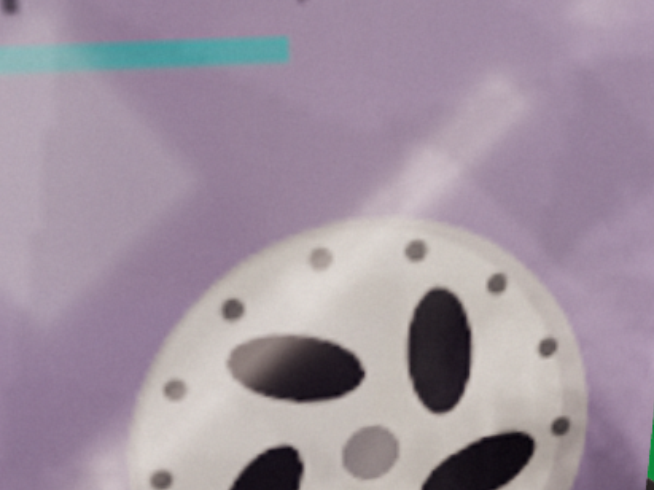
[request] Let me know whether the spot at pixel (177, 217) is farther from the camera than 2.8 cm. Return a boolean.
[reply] true
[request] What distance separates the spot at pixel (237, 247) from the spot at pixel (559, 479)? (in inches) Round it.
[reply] around 2 in
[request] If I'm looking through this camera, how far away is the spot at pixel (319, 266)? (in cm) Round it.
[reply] around 7 cm
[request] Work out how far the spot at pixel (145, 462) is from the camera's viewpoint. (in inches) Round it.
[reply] around 3 in
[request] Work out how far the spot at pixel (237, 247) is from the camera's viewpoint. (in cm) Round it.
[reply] around 7 cm
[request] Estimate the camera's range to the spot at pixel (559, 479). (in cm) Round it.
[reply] around 8 cm
